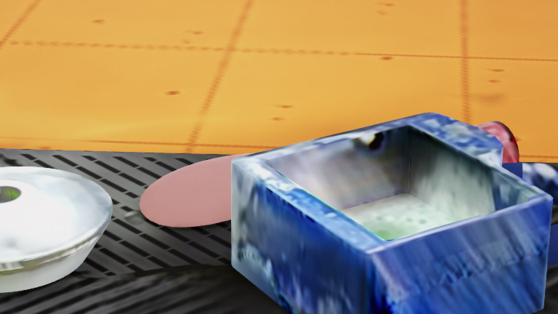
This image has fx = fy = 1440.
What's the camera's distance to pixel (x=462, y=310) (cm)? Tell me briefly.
Pixel (x=462, y=310) sits about 78.5 cm away.
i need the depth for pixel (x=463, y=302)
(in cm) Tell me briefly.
The depth is 78.4 cm.
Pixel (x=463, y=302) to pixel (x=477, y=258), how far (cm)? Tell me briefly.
Straight line: 2.6 cm.
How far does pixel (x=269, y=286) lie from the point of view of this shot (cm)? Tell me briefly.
Pixel (x=269, y=286) sits about 83.1 cm away.
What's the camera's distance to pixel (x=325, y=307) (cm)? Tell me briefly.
78.1 cm, roughly.
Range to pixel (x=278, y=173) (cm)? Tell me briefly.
Roughly 82.7 cm.
